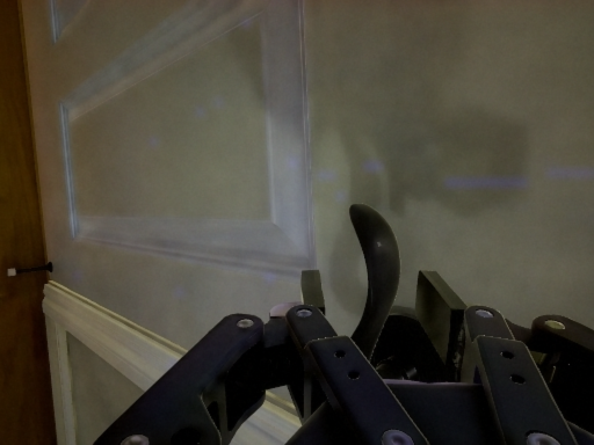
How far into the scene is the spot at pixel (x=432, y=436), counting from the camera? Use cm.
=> 7.6 cm.
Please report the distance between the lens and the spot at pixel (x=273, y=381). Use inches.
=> 4.6 in.
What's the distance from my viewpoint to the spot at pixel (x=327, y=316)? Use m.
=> 0.274 m.
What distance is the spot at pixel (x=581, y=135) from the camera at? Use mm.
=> 162 mm.
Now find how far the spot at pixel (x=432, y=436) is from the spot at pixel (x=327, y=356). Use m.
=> 0.027 m.
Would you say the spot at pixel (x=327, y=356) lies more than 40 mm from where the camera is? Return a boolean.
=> True
